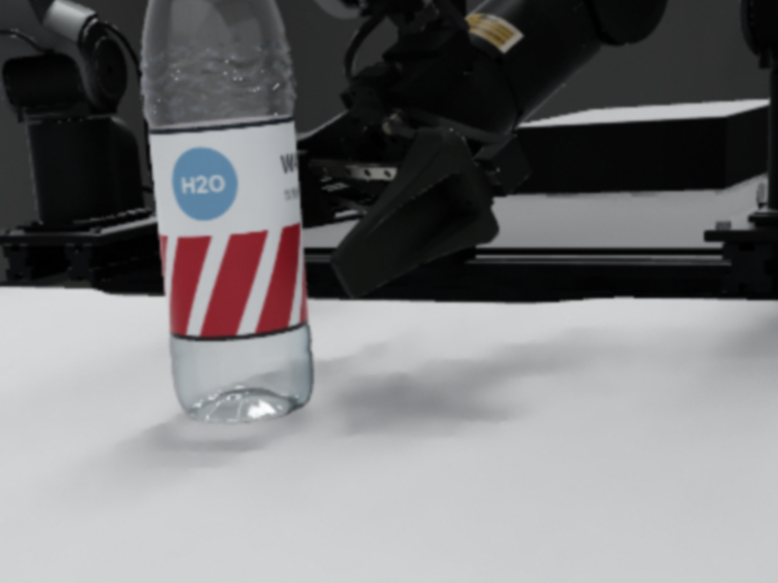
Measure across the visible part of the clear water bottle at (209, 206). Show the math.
True span ≈ 6.2 cm
Endpoints: (156, 210), (300, 201)
Apparent span = √((300 − 156)² + (210 − 201)²) = 144 px
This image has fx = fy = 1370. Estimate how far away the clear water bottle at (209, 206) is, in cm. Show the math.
Depth = focal length × true span / apparent span = 1370 × 6.2 / 144 = 59.0 cm
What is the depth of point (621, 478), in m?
0.479
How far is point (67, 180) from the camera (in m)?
1.134
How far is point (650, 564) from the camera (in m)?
0.399
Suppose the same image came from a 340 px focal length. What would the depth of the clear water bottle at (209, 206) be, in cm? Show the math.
Depth = focal length × true span / apparent span = 340 × 6.2 / 144 = 14.6 cm
